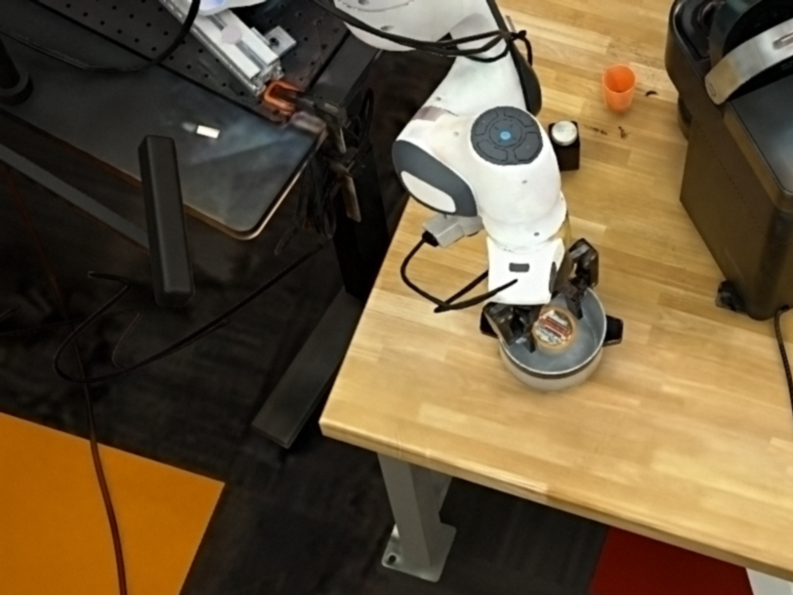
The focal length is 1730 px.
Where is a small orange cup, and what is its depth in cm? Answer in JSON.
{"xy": [621, 82], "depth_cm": 212.0}
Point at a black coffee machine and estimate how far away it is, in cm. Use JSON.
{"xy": [751, 161], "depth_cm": 177.9}
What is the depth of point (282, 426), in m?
2.693
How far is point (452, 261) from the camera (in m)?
2.056
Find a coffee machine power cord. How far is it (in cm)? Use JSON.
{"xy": [780, 312], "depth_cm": 199.8}
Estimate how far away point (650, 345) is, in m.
2.009
